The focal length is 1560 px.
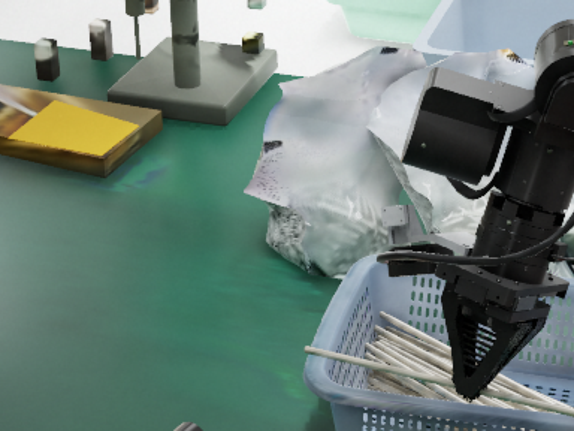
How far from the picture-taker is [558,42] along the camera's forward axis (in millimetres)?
1083

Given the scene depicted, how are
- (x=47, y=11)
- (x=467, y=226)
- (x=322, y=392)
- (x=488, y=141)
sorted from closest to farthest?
(x=488, y=141) → (x=322, y=392) → (x=467, y=226) → (x=47, y=11)

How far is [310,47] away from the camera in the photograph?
2118 mm

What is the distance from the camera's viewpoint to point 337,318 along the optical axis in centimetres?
132.9

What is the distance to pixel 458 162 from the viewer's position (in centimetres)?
111.0

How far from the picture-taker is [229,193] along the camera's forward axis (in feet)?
5.736

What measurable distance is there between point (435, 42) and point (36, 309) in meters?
0.635

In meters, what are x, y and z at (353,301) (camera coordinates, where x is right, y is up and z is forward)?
(0.058, -0.075, 1.363)

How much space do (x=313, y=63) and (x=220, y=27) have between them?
18.4 cm

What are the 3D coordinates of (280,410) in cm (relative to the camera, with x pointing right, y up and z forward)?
(-0.6, -17.3, 138.4)

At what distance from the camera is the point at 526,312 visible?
1120 millimetres

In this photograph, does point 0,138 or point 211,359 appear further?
point 0,138

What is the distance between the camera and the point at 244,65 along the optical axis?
1.992m

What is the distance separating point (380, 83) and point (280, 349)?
0.285 meters

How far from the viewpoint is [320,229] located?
1.563m

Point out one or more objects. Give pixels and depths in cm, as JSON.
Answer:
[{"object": "silver rod", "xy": [360, 362], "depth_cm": 121.7}]

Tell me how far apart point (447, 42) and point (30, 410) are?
2.646 feet
